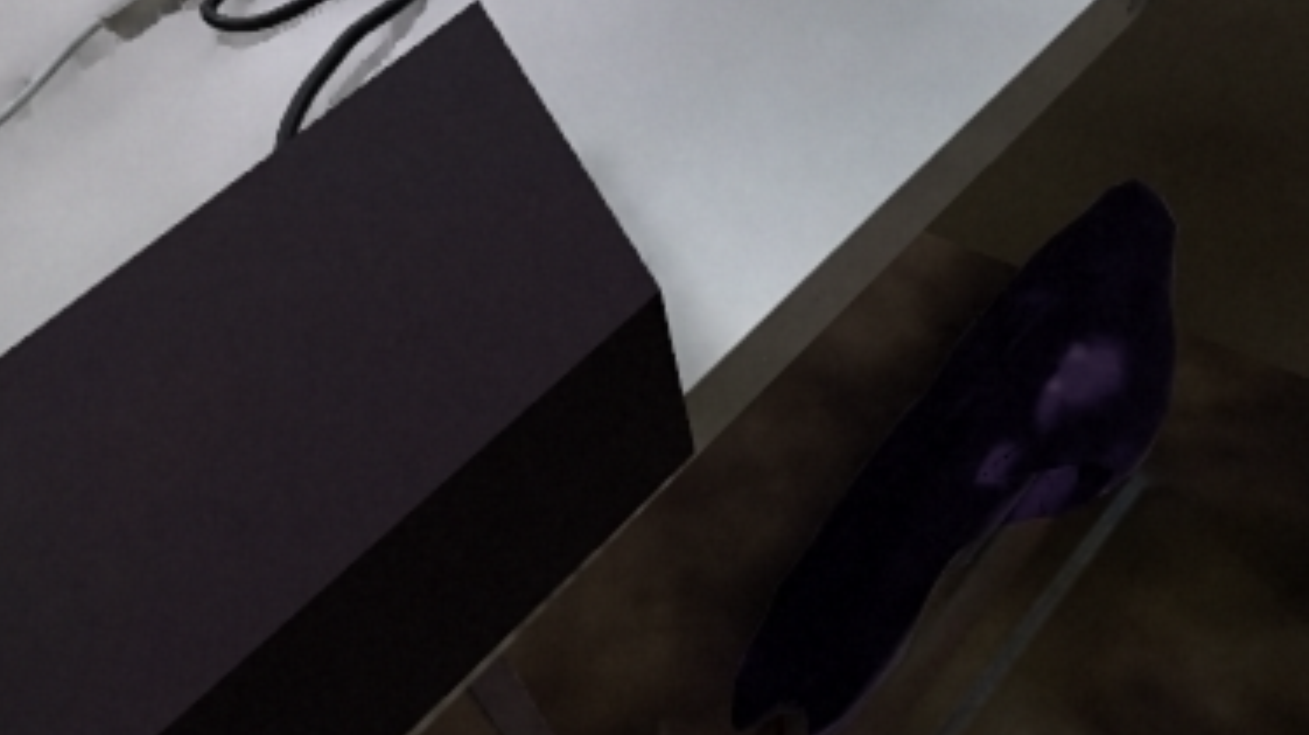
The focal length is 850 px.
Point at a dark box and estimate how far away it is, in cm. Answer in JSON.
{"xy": [155, 600], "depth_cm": 12.9}
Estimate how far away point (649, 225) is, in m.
0.227
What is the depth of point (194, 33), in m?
0.380
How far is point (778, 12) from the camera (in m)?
0.273
